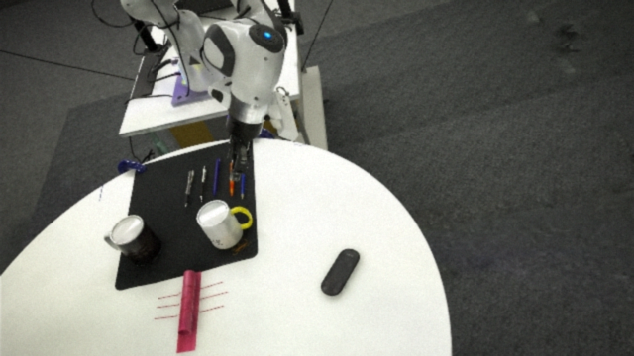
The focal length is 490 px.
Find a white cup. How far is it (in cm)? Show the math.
Position in the image: (217, 222)
Edge pixels: (206, 203), (240, 237)
Apparent size = √((240 − 206)² + (237 − 203)²) = 48 px
True size ≈ 11.7 cm
Depth = focal length × true size ÷ apparent size = 490 × 11.7 ÷ 48 = 119.4 cm
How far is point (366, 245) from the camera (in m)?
1.108
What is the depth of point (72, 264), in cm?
128.5
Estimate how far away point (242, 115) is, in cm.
95.6
